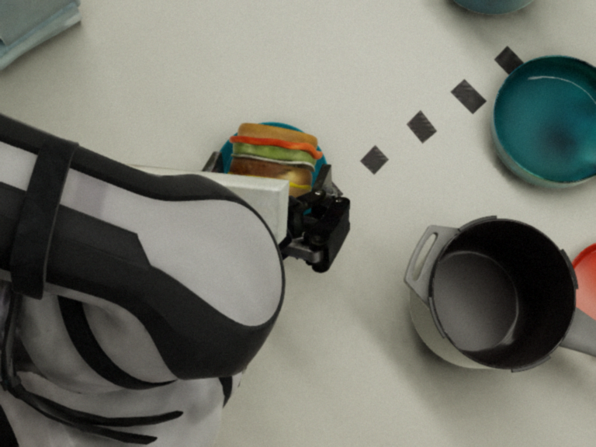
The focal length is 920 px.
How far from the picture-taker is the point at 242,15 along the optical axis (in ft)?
2.68

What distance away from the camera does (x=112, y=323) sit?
0.42 meters

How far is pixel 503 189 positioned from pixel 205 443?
0.38m

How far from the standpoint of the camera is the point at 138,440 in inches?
18.74

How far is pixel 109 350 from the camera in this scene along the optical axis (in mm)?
435

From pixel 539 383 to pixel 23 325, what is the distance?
1.495 ft

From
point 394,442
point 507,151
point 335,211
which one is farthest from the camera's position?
point 507,151

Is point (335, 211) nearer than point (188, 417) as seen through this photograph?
No

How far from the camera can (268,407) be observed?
0.75m

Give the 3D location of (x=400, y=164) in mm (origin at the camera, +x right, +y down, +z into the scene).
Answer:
(88, -51, 789)

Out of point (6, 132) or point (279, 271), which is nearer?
point (6, 132)

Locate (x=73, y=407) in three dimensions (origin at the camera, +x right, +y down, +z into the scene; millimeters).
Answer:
(-115, 95, 472)

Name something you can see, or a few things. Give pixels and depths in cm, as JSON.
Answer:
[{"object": "black pot", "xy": [473, 306], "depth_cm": 75.6}]

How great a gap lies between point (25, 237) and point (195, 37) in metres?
0.50

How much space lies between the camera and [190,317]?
0.41m

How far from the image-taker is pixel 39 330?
44.6 centimetres

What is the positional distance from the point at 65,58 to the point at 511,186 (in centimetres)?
40.4

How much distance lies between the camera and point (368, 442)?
741 millimetres
